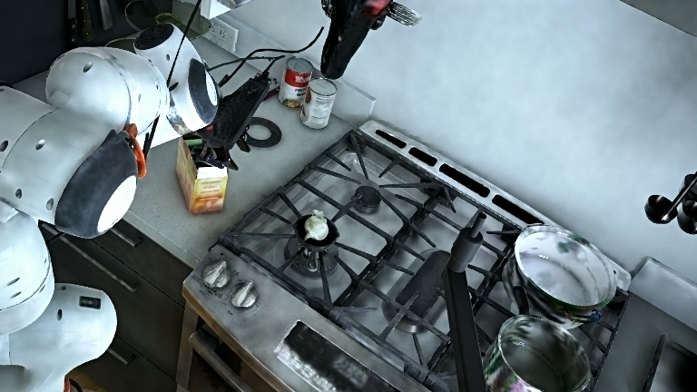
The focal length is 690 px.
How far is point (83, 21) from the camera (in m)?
1.688
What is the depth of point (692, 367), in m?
1.496
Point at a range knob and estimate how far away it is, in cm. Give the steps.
Position in the image: (219, 276)
Endpoints: (203, 280), (229, 270)
Size in the image = √((229 - 203)² + (280 - 270)²) = 28 px
Real size ≈ 5.7 cm
Distance = focal length × real size / size in the image = 690 × 5.7 / 28 = 140.5 cm
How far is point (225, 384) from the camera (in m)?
1.503
